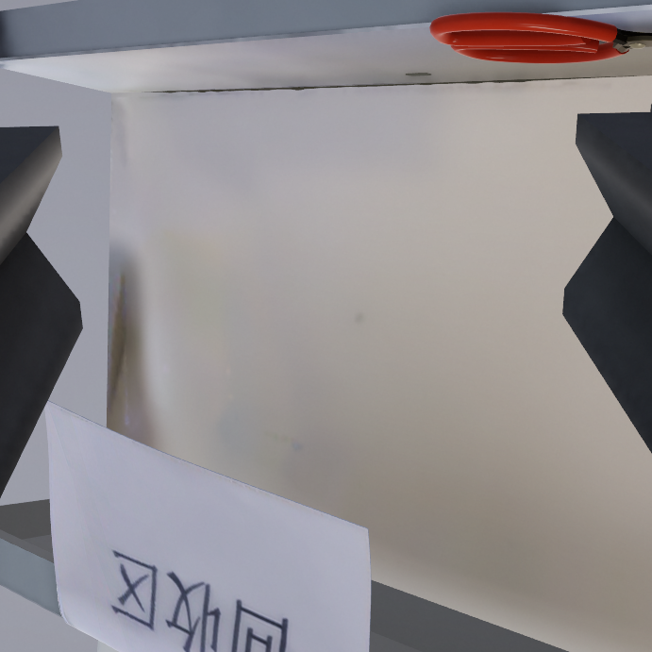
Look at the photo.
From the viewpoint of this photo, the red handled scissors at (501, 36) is 54.5 cm away.
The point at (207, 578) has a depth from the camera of 63.8 cm.
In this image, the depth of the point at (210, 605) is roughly 63.9 cm.
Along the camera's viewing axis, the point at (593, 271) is 10.8 cm out.
